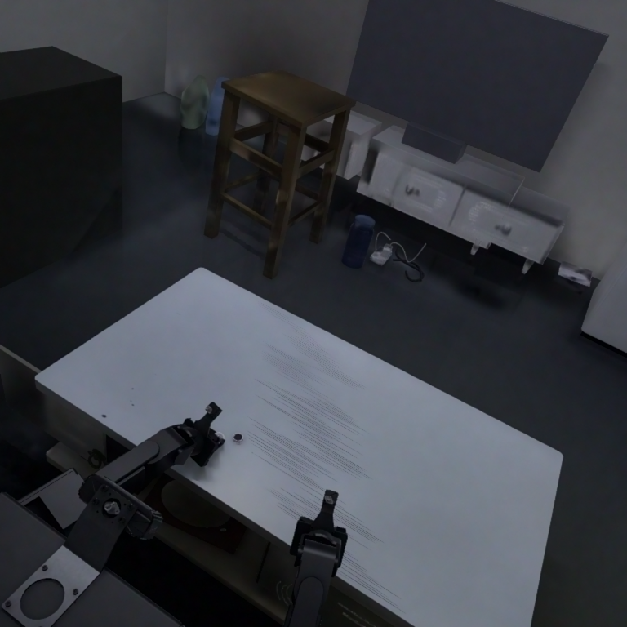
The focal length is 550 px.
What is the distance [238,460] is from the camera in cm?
131.7

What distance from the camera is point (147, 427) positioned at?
1333 mm

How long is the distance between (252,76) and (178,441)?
6.362 feet

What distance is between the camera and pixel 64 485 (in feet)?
3.283

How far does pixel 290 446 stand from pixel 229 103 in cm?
167.9

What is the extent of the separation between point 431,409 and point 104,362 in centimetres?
92.4

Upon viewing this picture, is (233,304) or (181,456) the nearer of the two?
(181,456)

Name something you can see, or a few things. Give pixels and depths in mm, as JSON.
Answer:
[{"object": "brown board", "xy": [227, 536], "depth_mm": 1495}, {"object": "dark blue flask", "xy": [358, 229], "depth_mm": 2796}, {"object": "tall wooden stool", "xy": [285, 86], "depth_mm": 2519}]

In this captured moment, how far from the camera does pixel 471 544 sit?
127.7 centimetres

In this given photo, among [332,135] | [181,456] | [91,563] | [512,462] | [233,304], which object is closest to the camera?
[91,563]

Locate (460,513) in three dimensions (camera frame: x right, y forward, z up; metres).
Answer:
(0.361, 1.336, -0.489)

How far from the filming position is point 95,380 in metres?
1.411

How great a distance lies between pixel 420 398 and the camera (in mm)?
1613

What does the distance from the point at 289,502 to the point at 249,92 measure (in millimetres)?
1773

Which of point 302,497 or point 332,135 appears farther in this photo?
point 332,135

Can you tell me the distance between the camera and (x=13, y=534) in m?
0.585

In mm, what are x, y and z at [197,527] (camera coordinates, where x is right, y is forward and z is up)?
(-319, 1497, -588)

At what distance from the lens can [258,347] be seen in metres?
1.635
